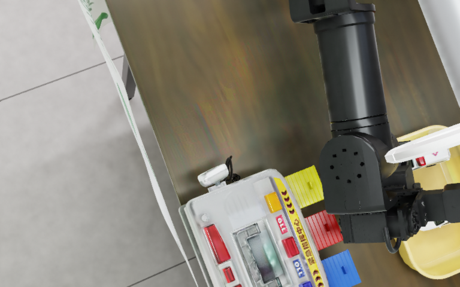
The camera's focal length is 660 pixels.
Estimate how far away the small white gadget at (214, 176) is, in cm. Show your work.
True size ~ 4.7 cm
Opposite edges: (200, 184), (228, 170)
Size in the image = sqrt((228 - 200)**2 + (184 - 170)**2) = 31 px
Distance from the camera = focal length * true size / size in the image = 660 * 4.7 / 31 = 100.1 cm
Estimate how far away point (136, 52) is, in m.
1.132
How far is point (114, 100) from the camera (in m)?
1.856
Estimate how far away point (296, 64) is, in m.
1.180
